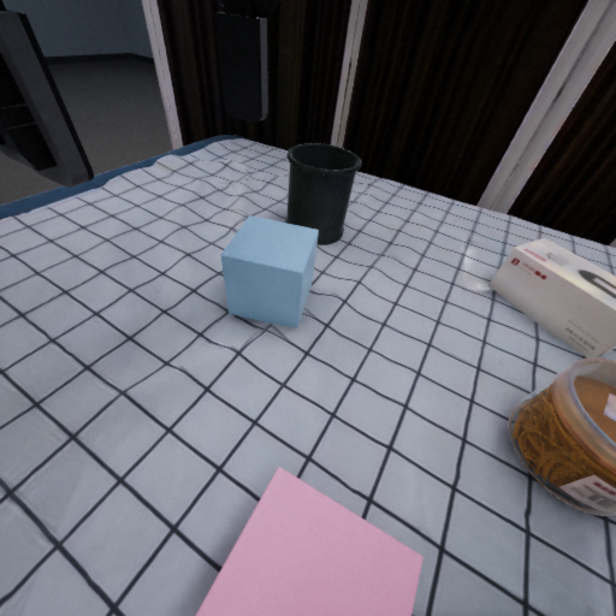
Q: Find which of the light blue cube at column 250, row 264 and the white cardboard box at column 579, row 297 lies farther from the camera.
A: Farther: the white cardboard box
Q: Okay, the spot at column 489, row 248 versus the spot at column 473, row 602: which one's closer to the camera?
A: The spot at column 473, row 602 is nearer.
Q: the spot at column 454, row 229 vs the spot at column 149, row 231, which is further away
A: The spot at column 454, row 229 lies farther out.
